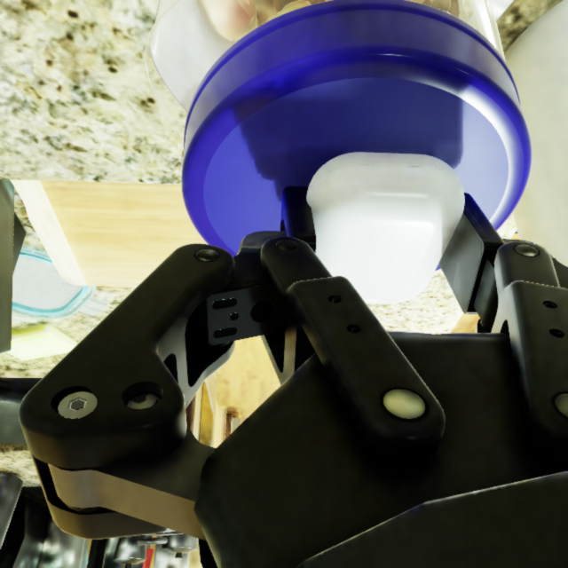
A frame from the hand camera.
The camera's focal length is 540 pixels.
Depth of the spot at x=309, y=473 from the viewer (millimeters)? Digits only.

75

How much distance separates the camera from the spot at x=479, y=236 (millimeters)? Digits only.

138

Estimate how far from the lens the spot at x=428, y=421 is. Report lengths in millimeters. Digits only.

75

